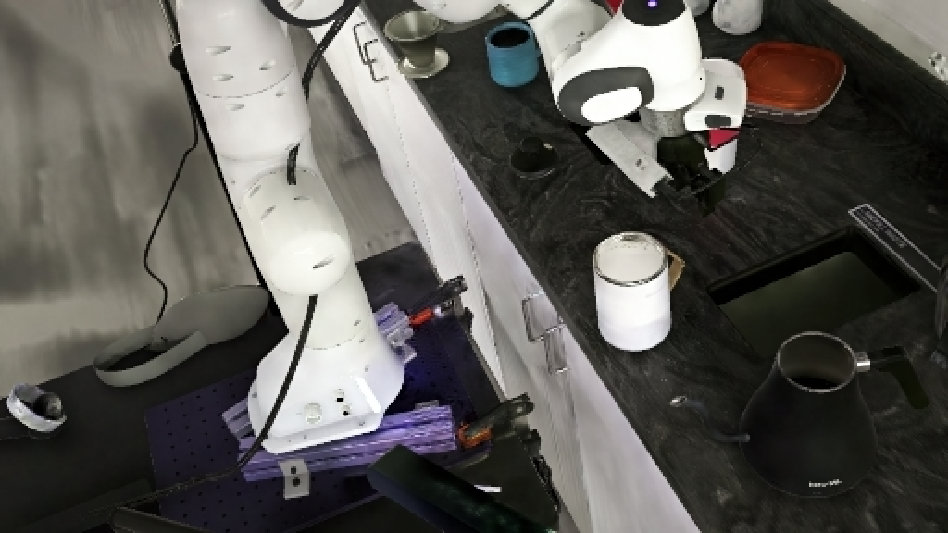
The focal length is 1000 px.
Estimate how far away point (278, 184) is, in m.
1.122
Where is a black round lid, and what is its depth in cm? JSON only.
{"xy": [534, 167], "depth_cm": 155.4}
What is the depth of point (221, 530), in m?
1.336
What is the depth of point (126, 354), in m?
1.608
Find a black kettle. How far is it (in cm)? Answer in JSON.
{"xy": [795, 439], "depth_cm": 106.7}
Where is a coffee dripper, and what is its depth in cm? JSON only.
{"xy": [417, 47], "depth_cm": 177.4}
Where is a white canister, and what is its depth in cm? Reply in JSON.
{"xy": [639, 260], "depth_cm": 129.0}
